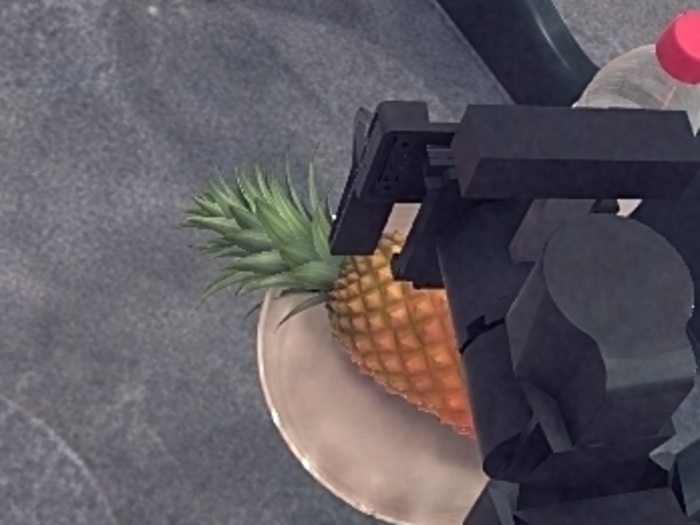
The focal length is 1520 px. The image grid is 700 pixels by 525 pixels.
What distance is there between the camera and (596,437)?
21.29 inches

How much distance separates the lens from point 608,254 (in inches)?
21.21

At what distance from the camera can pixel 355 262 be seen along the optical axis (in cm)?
79.9

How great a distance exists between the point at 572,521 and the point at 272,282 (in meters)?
0.283

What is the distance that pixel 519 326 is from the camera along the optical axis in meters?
0.554

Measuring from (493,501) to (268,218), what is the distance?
267 mm

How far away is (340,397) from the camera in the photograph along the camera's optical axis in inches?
32.91

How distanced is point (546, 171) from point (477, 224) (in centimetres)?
7.2

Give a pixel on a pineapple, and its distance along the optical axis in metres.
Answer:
(288, 250), 0.781 metres

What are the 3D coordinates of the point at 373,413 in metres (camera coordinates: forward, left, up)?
(0.837, -0.013, -0.082)

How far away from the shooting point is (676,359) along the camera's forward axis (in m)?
0.520

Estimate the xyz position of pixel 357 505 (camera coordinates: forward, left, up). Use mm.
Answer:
(777, -4, -123)

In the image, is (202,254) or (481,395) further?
(202,254)

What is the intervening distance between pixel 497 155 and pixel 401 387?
0.268 meters

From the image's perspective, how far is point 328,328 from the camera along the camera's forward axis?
0.851m

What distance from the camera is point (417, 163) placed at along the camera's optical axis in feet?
2.064

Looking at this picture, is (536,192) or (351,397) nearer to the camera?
(536,192)
